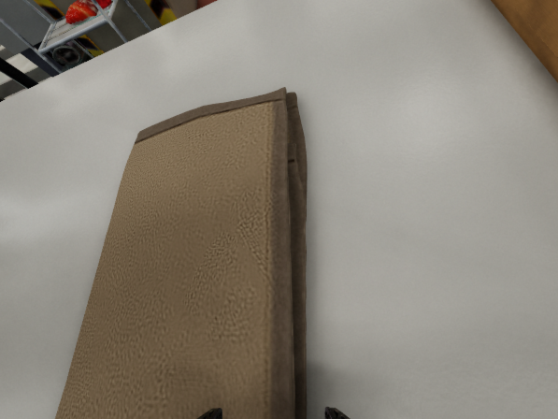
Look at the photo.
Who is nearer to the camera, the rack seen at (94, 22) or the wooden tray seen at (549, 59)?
The wooden tray.

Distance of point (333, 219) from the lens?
14.6cm.

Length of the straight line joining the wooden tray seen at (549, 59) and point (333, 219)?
16.3cm.

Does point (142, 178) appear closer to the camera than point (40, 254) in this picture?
Yes.

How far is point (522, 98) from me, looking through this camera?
13.6cm.

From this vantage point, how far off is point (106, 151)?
25.1cm.

